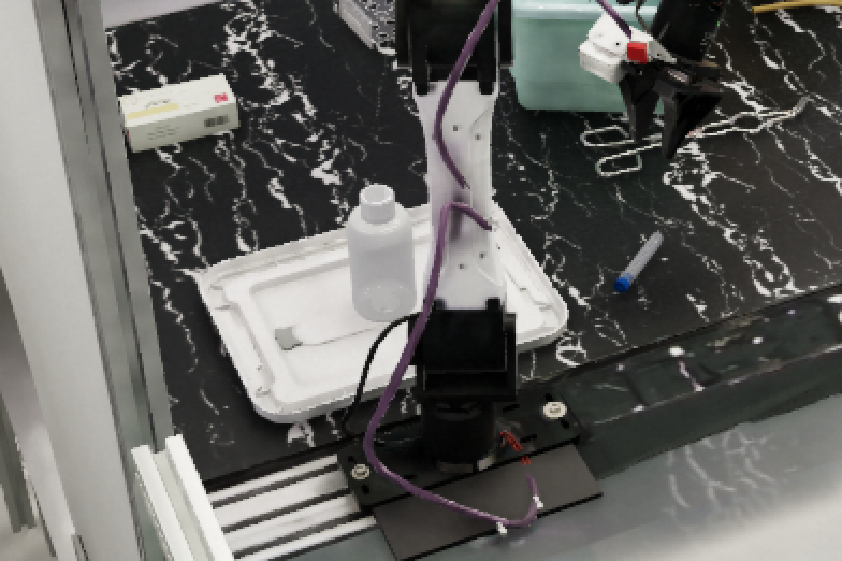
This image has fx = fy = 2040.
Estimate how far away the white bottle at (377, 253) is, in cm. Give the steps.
Real size ≈ 5.9 cm
Edges: (348, 256), (414, 250)
Size in the image = sqrt((414 - 348)^2 + (256 - 250)^2) = 66 px
Distance from the camera = focal length * real size / size in the image = 2040 * 5.9 / 66 = 182.4 cm
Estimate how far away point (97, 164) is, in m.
1.093
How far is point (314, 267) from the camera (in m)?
1.904
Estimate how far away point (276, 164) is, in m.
2.044
